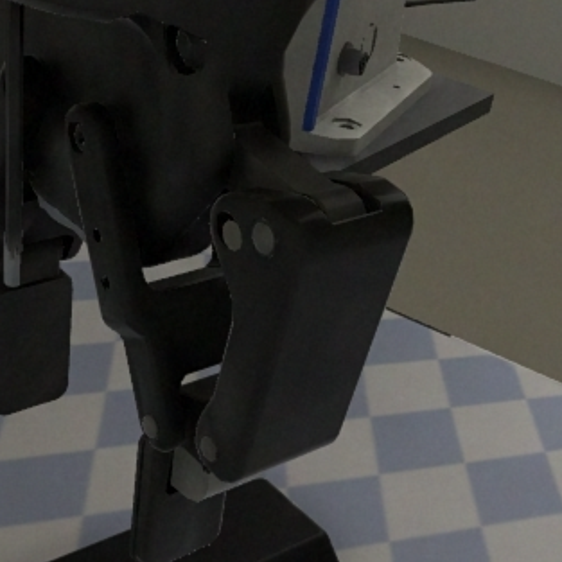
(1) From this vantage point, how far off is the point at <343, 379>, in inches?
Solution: Somewhere near 8.1 inches.
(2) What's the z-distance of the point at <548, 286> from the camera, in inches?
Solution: Roughly 84.6 inches.
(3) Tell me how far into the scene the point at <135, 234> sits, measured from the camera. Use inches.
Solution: Estimated at 8.3 inches.
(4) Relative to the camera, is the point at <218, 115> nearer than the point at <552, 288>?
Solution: Yes
